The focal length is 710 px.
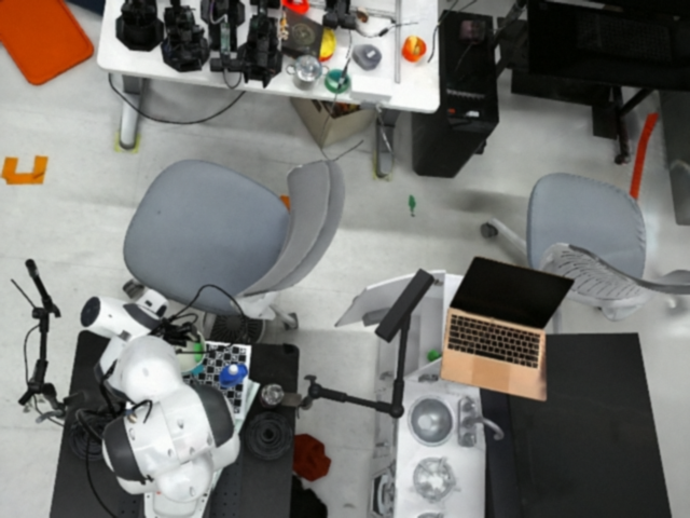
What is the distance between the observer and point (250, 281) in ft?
7.561

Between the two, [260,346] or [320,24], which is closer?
[260,346]

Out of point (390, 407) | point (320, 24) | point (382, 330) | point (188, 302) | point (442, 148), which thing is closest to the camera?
point (382, 330)

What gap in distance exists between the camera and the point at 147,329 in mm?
1501

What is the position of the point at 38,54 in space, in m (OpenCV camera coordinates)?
(-1.284, -0.855, 2.967)

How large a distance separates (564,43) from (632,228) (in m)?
0.751

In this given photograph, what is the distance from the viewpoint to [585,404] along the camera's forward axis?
7.815 ft

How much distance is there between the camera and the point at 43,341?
1710 millimetres

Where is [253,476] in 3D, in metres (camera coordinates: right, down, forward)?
(-0.244, 0.582, 1.899)

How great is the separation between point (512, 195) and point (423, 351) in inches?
48.64

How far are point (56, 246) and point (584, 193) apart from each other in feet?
6.755

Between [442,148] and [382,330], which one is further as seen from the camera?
[442,148]

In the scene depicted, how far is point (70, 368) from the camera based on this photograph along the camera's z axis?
2.625m

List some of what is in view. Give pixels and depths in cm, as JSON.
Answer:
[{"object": "gray office chair", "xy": [247, 243], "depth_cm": 233.8}, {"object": "laptop", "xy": [497, 315], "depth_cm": 208.4}]

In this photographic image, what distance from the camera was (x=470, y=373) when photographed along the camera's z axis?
2.024 m

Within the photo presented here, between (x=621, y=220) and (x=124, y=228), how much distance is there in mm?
1951

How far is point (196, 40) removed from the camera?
232.6cm

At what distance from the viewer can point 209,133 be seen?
302.6cm
